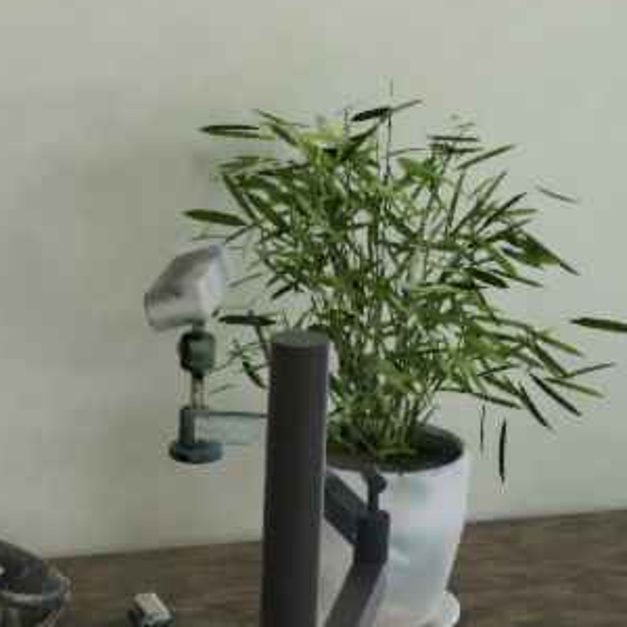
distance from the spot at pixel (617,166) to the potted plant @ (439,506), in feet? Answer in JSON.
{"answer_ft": 1.6}

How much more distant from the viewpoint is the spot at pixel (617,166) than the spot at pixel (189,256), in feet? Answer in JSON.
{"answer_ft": 1.9}

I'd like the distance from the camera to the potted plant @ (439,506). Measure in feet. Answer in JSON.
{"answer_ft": 7.9}

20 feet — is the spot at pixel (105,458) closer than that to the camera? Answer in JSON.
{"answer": true}

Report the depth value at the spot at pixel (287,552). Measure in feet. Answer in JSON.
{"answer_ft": 5.1}

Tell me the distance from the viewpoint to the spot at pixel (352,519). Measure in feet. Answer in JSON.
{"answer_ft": 6.3}

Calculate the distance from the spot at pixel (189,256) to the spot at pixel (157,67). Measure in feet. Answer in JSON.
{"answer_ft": 1.4}

